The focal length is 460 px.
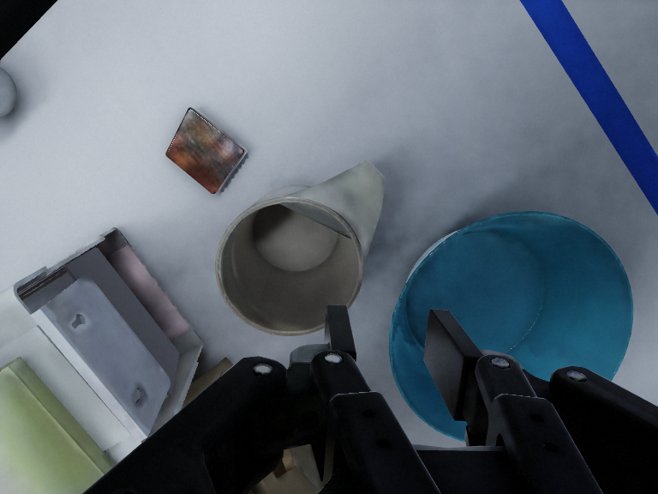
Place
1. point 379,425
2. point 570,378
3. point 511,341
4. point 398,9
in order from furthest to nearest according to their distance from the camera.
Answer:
point 511,341
point 398,9
point 570,378
point 379,425

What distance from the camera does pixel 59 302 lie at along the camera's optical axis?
230 mm

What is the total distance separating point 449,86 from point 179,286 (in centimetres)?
25.6

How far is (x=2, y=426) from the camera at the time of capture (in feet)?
0.71

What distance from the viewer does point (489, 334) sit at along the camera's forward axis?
389mm

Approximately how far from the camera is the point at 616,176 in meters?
0.36

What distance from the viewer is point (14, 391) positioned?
212 millimetres

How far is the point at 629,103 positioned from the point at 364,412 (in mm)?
368

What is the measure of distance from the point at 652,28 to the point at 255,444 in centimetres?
39.8

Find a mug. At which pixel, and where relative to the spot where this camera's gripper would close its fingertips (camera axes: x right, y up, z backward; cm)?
(321,260), offset (-2.7, 2.1, -18.9)

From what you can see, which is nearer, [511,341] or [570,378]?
[570,378]

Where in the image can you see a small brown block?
(215,153)

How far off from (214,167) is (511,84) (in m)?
0.23

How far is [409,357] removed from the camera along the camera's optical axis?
0.35 metres

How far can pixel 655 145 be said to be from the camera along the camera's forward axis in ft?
1.18

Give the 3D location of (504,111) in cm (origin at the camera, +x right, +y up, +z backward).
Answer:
(13.2, 10.1, -34.4)

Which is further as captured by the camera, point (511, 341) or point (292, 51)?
point (511, 341)

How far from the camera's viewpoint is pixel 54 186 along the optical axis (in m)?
0.33

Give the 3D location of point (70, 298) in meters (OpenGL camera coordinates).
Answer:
(-0.135, -0.027, -0.239)
